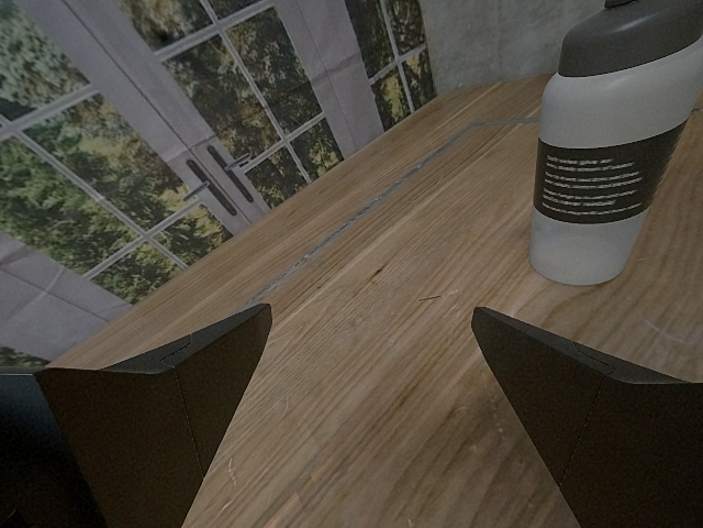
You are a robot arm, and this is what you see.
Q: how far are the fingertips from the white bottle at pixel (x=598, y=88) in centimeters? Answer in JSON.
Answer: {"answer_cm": 15}
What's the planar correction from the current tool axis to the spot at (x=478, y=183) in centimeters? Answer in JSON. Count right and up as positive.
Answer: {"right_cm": 16, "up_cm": 5}
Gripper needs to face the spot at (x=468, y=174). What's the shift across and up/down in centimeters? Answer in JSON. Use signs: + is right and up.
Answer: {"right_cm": 16, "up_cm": 6}
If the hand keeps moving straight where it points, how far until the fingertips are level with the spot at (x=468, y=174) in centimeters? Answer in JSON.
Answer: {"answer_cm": 30}
